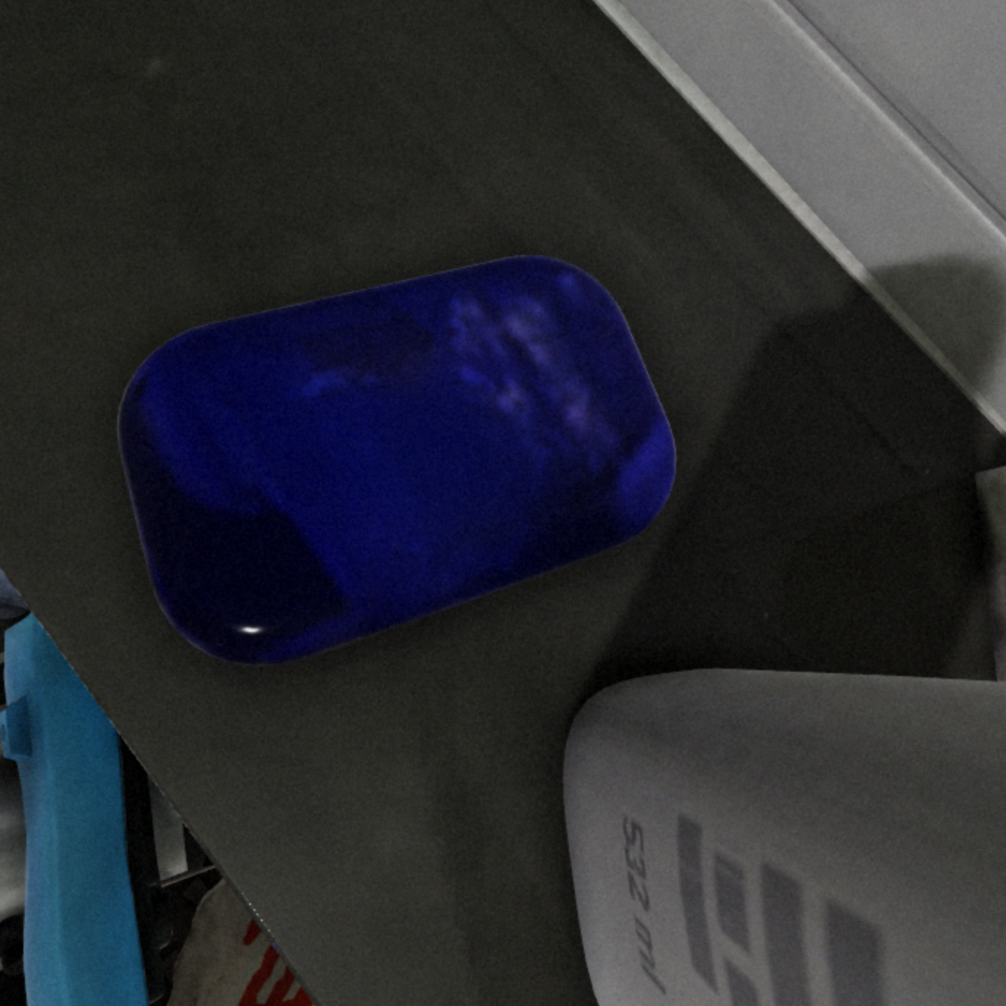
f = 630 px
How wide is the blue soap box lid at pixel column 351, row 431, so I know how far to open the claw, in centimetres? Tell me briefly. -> 6.8 cm, roughly.
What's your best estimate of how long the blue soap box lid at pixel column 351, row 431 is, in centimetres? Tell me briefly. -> 10.5 cm or so.
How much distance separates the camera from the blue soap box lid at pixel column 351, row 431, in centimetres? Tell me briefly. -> Approximately 12.3 cm.
